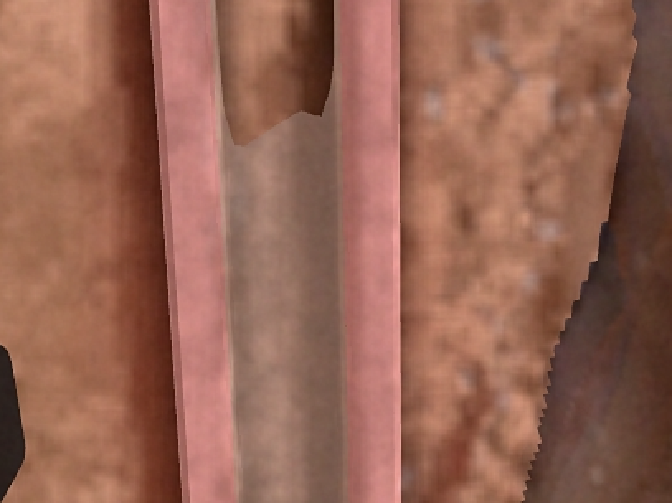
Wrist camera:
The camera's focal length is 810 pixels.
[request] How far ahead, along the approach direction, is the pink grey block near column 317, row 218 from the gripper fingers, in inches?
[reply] 3.8in in the pointing direction.
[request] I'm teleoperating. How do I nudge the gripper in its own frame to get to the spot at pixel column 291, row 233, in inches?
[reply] You'd move 0.6in left, 0.7in down and 3.7in forward.
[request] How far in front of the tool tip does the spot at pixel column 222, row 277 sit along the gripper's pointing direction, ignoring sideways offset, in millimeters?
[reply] Still 82mm.
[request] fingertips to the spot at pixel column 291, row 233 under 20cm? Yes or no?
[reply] yes
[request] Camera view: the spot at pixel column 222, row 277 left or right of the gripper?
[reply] Should be left.
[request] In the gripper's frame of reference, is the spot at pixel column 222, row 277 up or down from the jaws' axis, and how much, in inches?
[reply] The gripper should go 0.9in down.
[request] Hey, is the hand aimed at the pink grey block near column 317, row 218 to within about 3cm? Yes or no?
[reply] yes
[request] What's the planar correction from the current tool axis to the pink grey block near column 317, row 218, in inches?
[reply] Move the gripper 0.3in left and 0.6in down.
